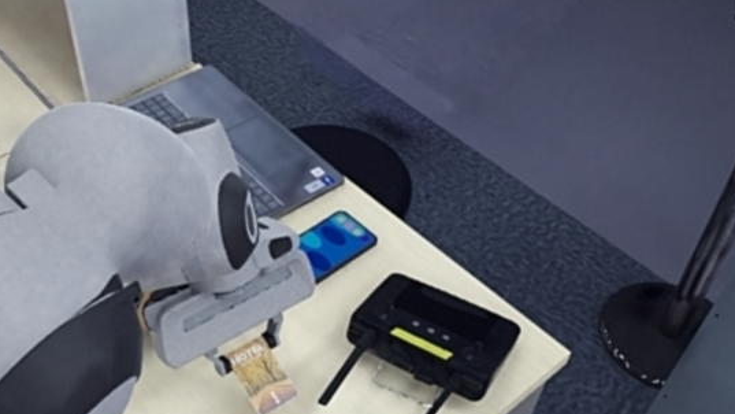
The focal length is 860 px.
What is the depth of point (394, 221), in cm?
123.8
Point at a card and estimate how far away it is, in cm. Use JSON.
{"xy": [258, 385], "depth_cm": 99.8}
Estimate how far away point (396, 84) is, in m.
2.632
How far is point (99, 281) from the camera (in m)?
0.439
